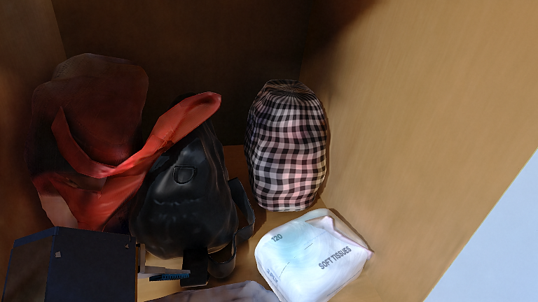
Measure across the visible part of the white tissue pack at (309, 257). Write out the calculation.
Physical size ≈ 14.5 cm
Opposite edges: (271, 287), (348, 227)
Size in the image = √((348 − 271)² + (287 − 227)²) = 98 px
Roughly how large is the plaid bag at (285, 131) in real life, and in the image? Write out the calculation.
Physical size ≈ 24.2 cm
Opposite edges: (285, 79), (285, 210)
Size in the image = 210 − 79 = 131 px
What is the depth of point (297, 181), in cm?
49.4
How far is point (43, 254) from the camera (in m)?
0.195
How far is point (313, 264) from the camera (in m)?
0.383
